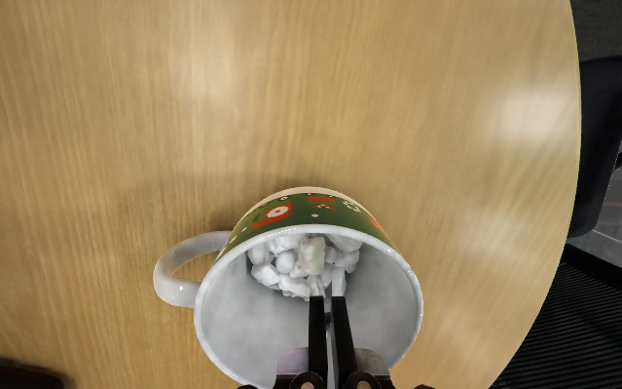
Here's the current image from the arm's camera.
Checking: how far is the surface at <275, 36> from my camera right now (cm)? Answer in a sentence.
The surface at <275, 36> is at a depth of 15.5 cm.
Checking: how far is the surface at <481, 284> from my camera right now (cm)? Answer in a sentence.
The surface at <481, 284> is at a depth of 23.8 cm.
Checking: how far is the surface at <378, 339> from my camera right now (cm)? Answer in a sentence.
The surface at <378, 339> is at a depth of 15.5 cm.
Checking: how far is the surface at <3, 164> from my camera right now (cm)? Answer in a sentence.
The surface at <3, 164> is at a depth of 17.5 cm.
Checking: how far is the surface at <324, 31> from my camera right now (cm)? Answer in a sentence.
The surface at <324, 31> is at a depth of 15.6 cm.
